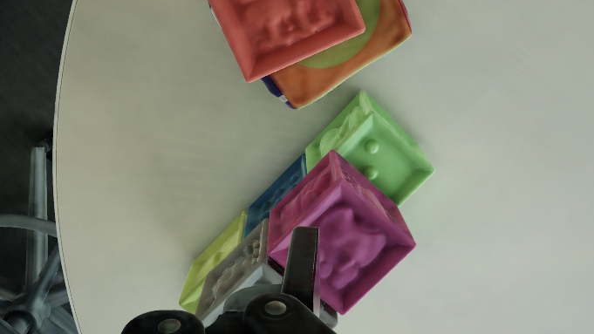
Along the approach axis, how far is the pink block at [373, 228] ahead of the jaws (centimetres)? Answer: Approximately 12.6 centimetres.
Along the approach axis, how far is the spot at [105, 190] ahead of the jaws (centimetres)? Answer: Approximately 21.9 centimetres.
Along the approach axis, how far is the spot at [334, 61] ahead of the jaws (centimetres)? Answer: Approximately 15.3 centimetres.
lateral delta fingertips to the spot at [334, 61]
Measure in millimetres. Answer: Looks like 37 millimetres to the left.
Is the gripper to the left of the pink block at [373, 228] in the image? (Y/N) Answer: N
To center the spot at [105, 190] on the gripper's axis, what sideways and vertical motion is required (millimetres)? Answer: To center the spot at [105, 190] on the tool axis, the gripper moves 188 millimetres to the left and 71 millimetres down.
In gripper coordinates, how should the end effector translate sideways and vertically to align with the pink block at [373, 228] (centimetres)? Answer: You'd move 1.7 centimetres to the left and 5.3 centimetres down.
